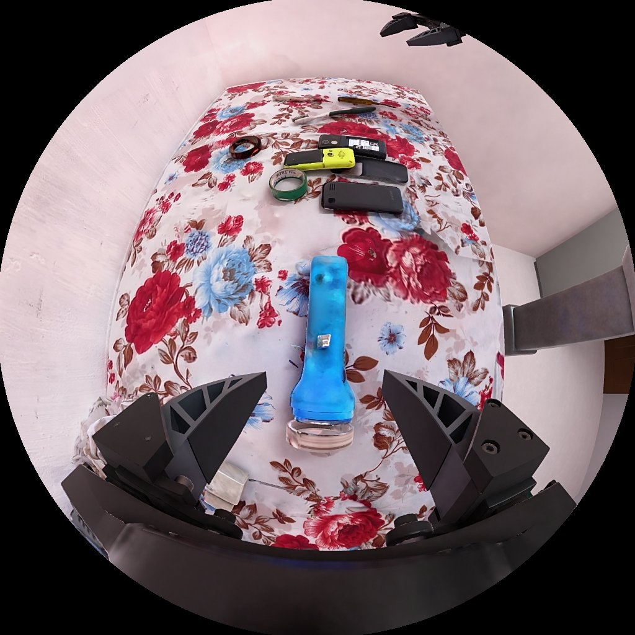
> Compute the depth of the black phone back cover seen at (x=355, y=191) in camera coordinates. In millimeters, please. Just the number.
253
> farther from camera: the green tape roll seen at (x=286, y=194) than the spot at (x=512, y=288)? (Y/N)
N
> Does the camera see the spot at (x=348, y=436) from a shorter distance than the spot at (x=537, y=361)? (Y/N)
Y
